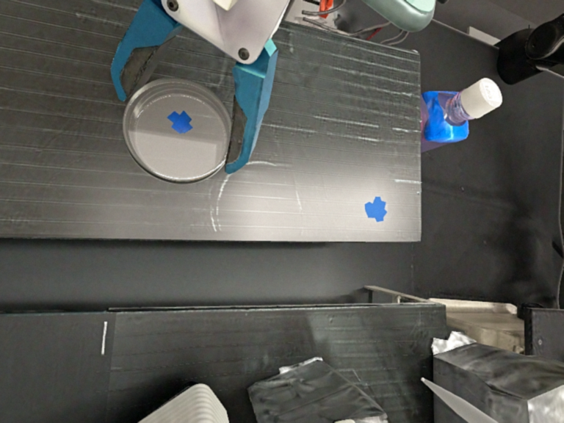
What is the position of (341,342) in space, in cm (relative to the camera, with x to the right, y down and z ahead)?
(6.7, 14.8, 35.7)

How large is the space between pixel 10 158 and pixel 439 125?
478mm

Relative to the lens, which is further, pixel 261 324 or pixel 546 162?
pixel 546 162

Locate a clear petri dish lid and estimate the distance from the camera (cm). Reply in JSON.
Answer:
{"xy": [198, 129], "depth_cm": 28.3}

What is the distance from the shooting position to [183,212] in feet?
1.018

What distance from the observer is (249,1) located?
188mm

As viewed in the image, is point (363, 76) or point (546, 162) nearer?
point (363, 76)

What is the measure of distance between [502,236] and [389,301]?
0.302m

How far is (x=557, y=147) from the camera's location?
72.5 cm

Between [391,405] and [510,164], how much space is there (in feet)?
1.872

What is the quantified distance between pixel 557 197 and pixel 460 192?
0.282 m

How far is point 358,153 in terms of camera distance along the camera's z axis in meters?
0.377

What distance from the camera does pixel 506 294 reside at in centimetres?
64.6

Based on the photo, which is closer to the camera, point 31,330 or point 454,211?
point 31,330

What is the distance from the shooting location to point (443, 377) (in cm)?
37.3

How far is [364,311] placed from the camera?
36.9 centimetres

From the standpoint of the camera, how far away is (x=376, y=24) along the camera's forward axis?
1.929 ft

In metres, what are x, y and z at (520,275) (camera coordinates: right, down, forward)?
(0.495, 0.134, 0.659)
